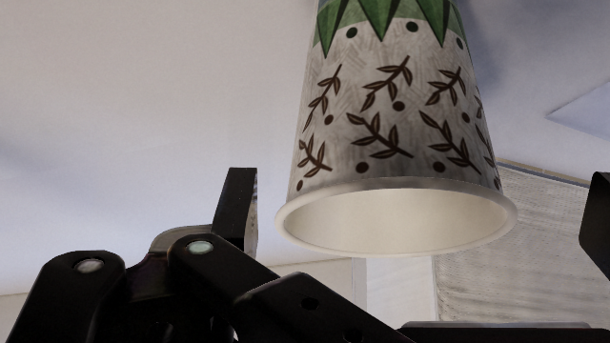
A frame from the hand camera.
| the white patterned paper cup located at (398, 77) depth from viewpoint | 209 millimeters |
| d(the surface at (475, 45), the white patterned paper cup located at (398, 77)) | 124 millimeters |
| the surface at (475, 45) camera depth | 315 millimeters |
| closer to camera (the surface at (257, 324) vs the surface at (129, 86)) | The surface at (257, 324) |
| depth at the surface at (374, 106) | 205 millimeters |
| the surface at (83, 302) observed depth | 94 millimeters |
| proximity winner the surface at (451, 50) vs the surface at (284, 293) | The surface at (284, 293) |
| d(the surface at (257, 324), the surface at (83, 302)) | 28 millimeters |
